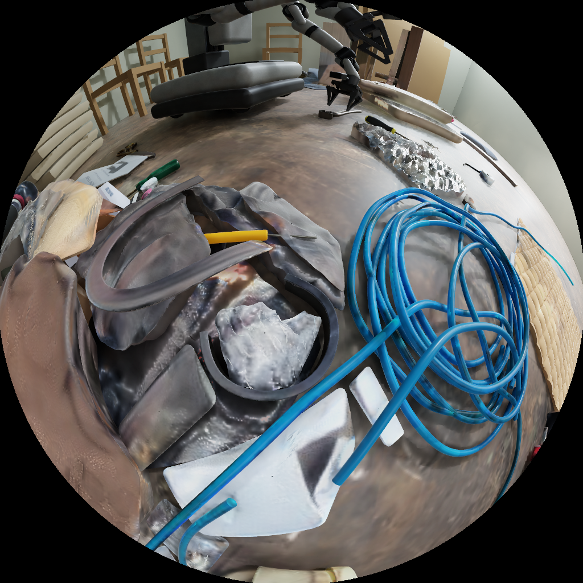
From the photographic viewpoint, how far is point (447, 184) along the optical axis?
32.2 cm

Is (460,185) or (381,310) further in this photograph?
(460,185)

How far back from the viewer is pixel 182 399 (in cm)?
13.9

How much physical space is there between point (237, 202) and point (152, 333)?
192mm

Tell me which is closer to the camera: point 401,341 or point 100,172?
point 401,341

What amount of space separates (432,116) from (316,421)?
1.24 m

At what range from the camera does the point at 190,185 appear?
0.21 metres

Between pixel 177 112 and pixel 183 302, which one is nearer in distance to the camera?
pixel 183 302

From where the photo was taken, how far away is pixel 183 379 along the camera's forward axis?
5.79 inches

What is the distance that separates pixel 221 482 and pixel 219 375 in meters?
0.09

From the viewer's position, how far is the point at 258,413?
6.12 inches

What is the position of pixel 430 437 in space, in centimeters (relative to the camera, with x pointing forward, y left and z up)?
(13.6, -14.4, -15.1)

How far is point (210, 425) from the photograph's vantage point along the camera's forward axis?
0.477 feet

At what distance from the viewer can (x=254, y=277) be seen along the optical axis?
0.21 meters

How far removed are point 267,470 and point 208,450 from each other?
0.200 ft

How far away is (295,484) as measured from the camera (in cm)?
10.8

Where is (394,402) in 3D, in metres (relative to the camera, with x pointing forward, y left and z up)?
(0.115, -0.072, -0.078)
